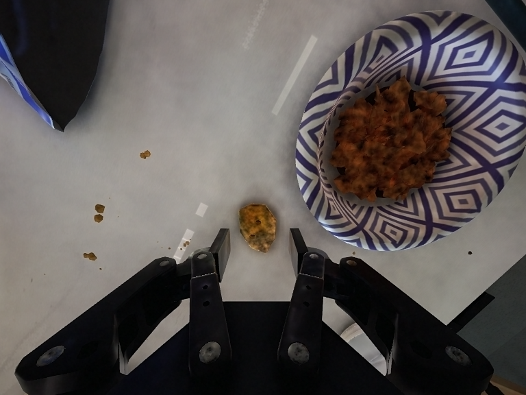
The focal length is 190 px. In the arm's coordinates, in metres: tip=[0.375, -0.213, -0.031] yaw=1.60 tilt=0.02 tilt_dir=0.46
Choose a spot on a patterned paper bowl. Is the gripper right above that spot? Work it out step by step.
Patterned paper bowl: pixel (403, 165)
Where the gripper would land: (260, 229)
Offset right in the image ≈ 0.110 m
Offset up in the image ≈ 0.058 m
Image right, in the arm's axes = (cos(yaw), sin(yaw)) = (cos(1.60), sin(1.60)) = (-0.029, 1.000)
Image up, in the arm's axes = (-sin(yaw), cos(yaw)) = (-1.000, -0.029)
Move = offset right × image right + offset up × image up = 0.110 × (-0.029, 1.000) + 0.058 × (-1.000, -0.029) = (-0.061, 0.108) m
New position = tip + move = (0.375, -0.213) + (-0.061, 0.108) = (0.314, -0.105) m
Distance to move = √((-0.061)² + 0.108²) = 0.124 m
Lined up (within 0.02 m)? 0.124 ≥ 0.02, so no
